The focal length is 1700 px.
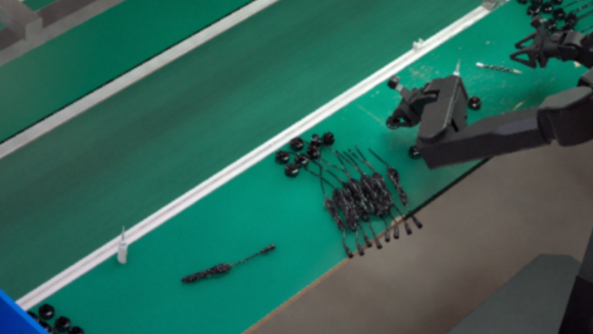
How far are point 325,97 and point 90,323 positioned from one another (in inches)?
41.62

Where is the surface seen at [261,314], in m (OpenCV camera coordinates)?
(-0.085, 0.359, 4.146)

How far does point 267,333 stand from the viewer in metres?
5.066

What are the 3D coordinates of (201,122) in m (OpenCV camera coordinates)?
(-0.259, -0.121, 4.626)

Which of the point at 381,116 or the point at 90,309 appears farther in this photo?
the point at 381,116

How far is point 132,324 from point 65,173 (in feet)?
1.777

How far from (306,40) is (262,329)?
87.1 centimetres

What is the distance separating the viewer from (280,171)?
14.813ft

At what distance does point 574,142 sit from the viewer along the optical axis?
4.049 meters

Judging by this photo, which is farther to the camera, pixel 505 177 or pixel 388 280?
pixel 505 177

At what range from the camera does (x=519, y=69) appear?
16.159 feet

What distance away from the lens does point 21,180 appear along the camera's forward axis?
4396 millimetres

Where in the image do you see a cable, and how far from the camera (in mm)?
(390, 177), 4519 mm

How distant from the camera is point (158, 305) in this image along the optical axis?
4.132 m

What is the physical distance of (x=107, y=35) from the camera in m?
4.837

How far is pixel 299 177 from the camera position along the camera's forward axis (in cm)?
450.5

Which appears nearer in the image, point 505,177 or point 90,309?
point 90,309

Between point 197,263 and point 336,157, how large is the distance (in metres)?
0.552
